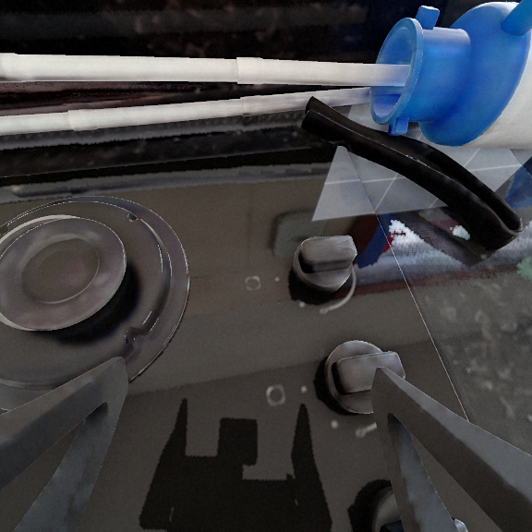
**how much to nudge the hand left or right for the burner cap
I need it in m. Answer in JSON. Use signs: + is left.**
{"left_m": 0.093}

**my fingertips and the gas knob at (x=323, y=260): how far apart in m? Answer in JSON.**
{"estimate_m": 0.092}

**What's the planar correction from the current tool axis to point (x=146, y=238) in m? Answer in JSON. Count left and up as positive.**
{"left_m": 0.071, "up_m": 0.016}

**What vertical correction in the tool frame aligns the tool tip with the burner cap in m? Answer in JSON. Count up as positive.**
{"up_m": 0.014}

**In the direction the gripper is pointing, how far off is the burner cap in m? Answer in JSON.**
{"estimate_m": 0.066}

